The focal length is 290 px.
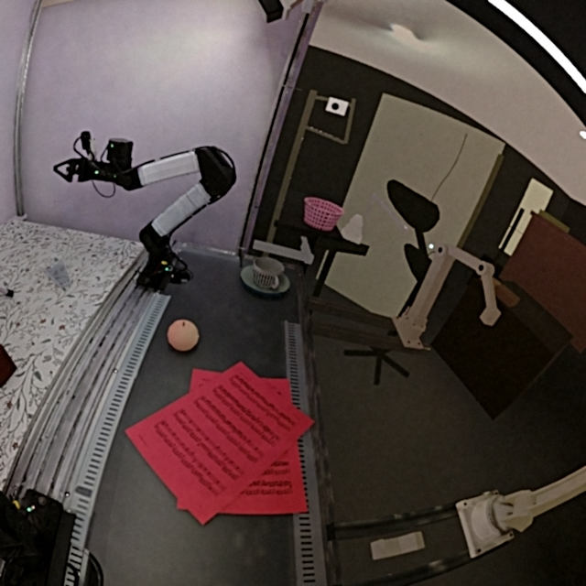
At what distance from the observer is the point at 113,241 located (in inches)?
35.32

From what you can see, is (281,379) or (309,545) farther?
(281,379)

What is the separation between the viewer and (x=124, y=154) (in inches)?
24.69

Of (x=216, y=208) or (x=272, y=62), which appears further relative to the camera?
(x=216, y=208)

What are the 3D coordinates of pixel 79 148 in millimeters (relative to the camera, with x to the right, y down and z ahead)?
(-775, -523, 780)

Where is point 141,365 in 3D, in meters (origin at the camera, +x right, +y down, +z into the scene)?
(-0.317, 0.152, 0.548)

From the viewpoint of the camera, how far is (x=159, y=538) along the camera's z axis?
0.296 meters

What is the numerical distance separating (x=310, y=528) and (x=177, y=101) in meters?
1.120

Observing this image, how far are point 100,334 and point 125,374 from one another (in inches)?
6.27

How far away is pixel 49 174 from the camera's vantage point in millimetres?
813

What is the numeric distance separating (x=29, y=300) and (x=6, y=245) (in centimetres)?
38.3

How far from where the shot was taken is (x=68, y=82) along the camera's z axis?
2.065ft

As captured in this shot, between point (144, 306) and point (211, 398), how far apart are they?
1.071 ft

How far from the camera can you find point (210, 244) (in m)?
1.032

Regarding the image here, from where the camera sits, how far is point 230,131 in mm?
810

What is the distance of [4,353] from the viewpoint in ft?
1.221

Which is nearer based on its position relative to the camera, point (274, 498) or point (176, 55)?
point (274, 498)
